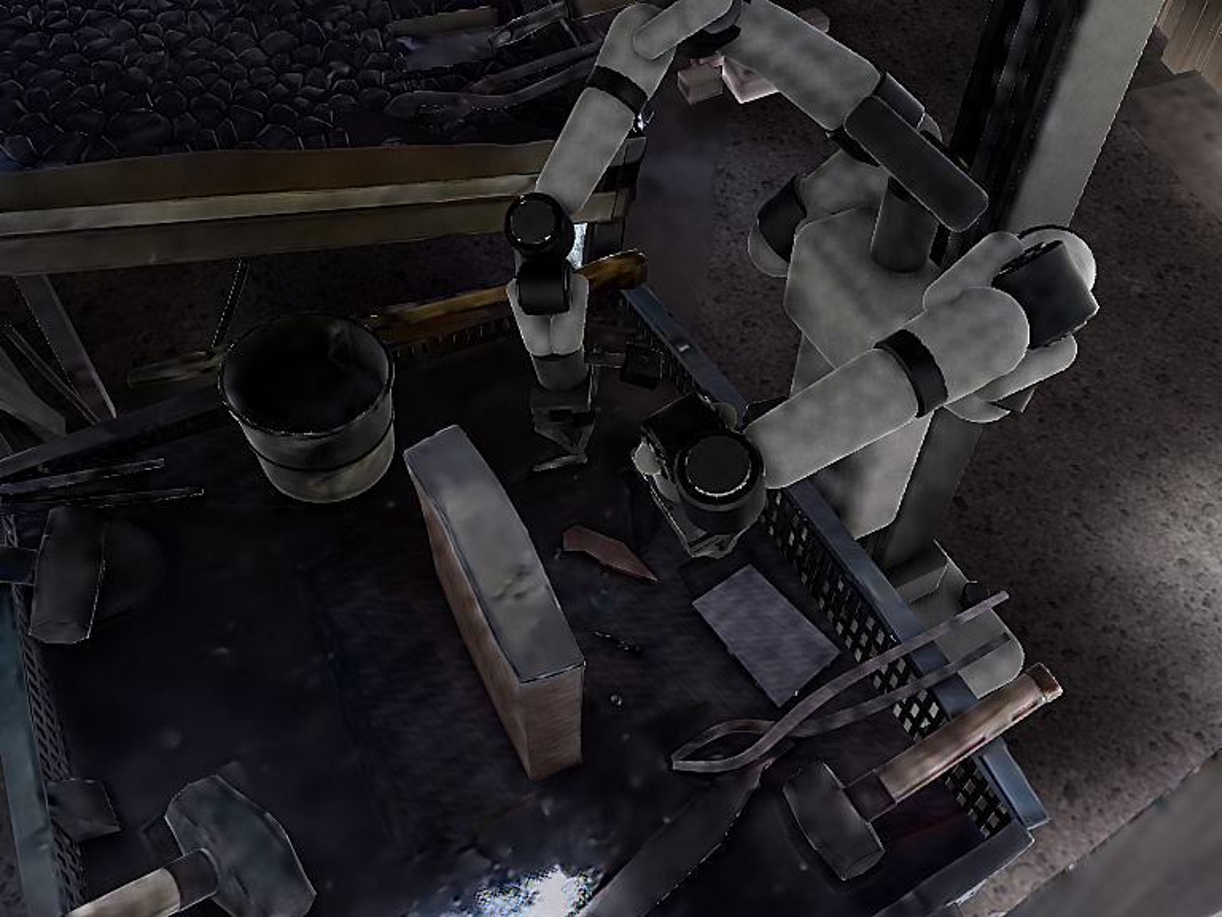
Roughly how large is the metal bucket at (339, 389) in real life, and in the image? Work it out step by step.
Actual size ≈ 23.8 cm
Edge pixels: (272, 318), (370, 485)
Apparent size = √((370 - 272)² + (485 - 318)²) = 194 px
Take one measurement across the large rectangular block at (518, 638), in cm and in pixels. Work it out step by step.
Actual size ≈ 38.7 cm
Edge pixels: (429, 436), (574, 765)
Apparent size = √((574 - 429)² + (765 - 436)²) = 360 px
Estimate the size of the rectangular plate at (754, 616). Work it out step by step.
Actual size ≈ 16.2 cm
Edge pixels: (721, 582), (809, 681)
Apparent size = √((809 - 721)² + (681 - 582)²) = 132 px
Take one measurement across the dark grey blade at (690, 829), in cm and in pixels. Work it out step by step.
Actual size ≈ 5.1 cm
Edge pixels: (677, 816), (711, 851)
Apparent size = √((711 - 677)² + (851 - 816)²) = 49 px
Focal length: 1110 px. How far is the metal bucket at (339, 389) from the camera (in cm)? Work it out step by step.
Depth = focal length · actual size / apparent size = 1110 · 23.8 / 194 = 136.2 cm
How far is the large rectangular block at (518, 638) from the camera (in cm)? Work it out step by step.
Depth = focal length · actual size / apparent size = 1110 · 38.7 / 360 = 119.3 cm
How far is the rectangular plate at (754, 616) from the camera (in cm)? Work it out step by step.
Depth = focal length · actual size / apparent size = 1110 · 16.2 / 132 = 136.2 cm
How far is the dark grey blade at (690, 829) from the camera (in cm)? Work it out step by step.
Depth = focal length · actual size / apparent size = 1110 · 5.1 / 49 = 115.5 cm
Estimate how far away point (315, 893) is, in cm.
110.7
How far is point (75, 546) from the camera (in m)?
1.27
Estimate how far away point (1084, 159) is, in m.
1.10
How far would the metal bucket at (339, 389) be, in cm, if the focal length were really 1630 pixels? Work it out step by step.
Depth = focal length · actual size / apparent size = 1630 · 23.8 / 194 = 200.0 cm
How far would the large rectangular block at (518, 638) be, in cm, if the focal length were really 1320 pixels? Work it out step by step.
Depth = focal length · actual size / apparent size = 1320 · 38.7 / 360 = 141.9 cm
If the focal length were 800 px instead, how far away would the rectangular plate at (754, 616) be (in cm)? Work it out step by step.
Depth = focal length · actual size / apparent size = 800 · 16.2 / 132 = 98.2 cm
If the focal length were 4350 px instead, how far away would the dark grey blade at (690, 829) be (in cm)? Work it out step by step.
Depth = focal length · actual size / apparent size = 4350 · 5.1 / 49 = 452.8 cm
